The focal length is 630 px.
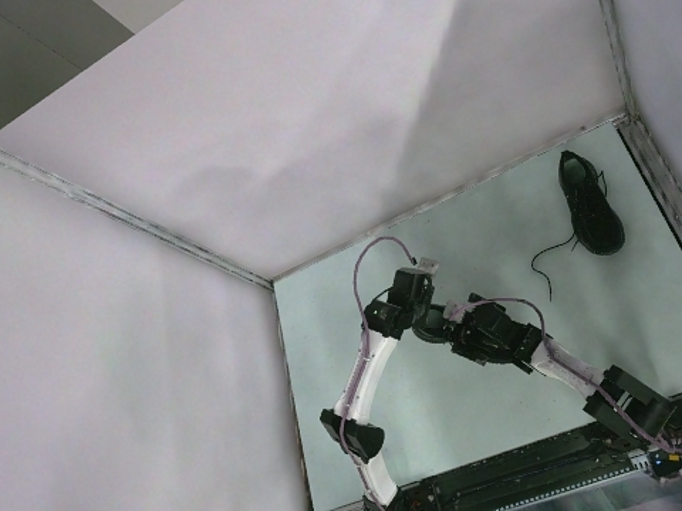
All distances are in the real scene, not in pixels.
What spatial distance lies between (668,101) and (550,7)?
308 mm

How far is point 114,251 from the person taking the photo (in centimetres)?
151.6

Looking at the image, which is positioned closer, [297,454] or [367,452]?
[367,452]

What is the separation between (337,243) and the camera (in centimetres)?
195.1

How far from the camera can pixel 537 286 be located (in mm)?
1579

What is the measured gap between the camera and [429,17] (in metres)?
1.245

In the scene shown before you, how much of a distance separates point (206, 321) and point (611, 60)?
121.6cm

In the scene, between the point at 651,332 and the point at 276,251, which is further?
the point at 276,251

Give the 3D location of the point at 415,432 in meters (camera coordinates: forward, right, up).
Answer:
(1.619, 0.193, -0.457)

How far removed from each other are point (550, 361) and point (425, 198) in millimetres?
806

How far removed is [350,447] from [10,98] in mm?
1835

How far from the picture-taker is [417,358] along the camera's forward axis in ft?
5.526

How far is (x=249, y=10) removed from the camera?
3.765 ft

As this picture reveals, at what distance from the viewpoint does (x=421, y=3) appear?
1.210 meters

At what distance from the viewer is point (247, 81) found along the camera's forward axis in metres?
1.296

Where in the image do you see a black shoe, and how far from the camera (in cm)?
[590,216], 148.1 cm

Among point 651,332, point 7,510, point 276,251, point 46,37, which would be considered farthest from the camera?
point 46,37

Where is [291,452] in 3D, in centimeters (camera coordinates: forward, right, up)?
(180.0, -13.9, -55.9)
